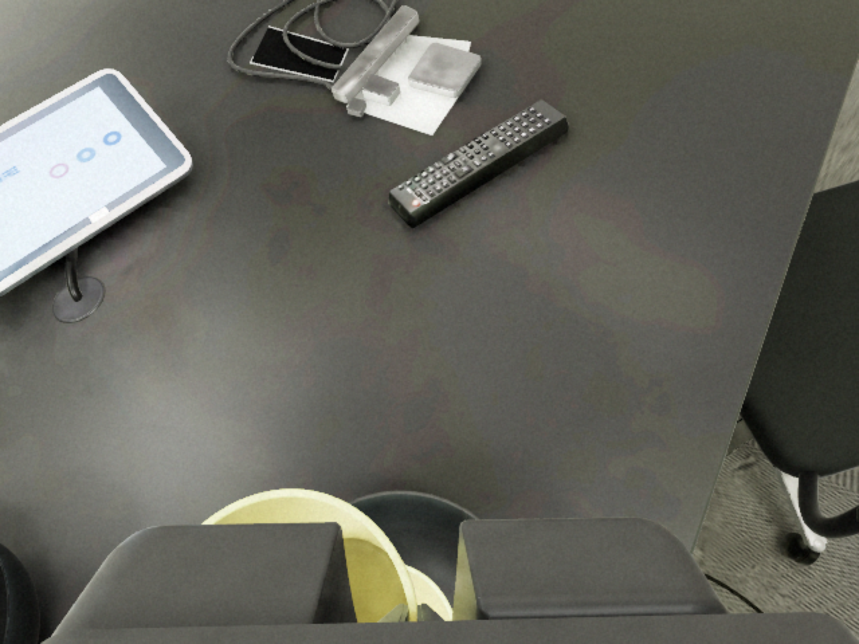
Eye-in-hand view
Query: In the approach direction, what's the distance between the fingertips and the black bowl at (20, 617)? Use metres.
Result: 0.154m.
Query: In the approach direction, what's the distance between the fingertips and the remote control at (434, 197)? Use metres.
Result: 0.427m.
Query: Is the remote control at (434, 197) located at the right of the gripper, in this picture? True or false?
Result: True.
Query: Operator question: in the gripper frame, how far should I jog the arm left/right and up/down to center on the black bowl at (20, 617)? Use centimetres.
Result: 25.9cm to the left, then 17.6cm down.
